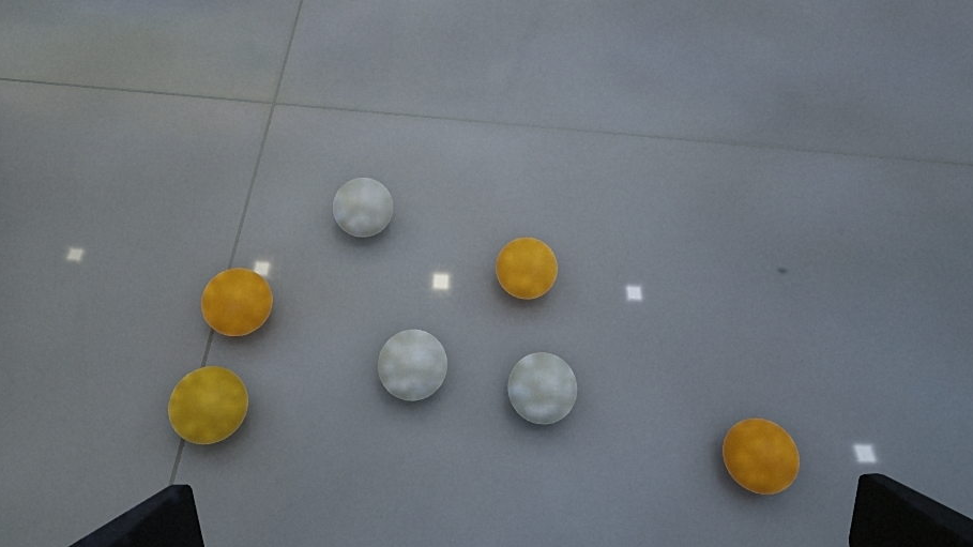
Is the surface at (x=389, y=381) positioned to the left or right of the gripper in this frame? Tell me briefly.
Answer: The surface at (x=389, y=381)? left.
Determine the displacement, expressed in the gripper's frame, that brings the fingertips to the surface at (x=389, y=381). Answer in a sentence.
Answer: In the gripper frame, the offset from the fingertips to the surface at (x=389, y=381) is 6.1 cm left, 14.3 cm down and 24.1 cm forward.
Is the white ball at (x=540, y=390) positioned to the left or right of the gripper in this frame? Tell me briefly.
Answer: The white ball at (x=540, y=390)? right.
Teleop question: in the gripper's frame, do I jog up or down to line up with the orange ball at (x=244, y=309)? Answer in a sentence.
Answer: The gripper should go down.
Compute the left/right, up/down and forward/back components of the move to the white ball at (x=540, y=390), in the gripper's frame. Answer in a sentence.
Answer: You'd move 2.4 cm right, 14.6 cm down and 23.8 cm forward.
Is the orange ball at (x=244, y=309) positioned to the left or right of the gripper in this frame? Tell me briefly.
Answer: The orange ball at (x=244, y=309)? left.
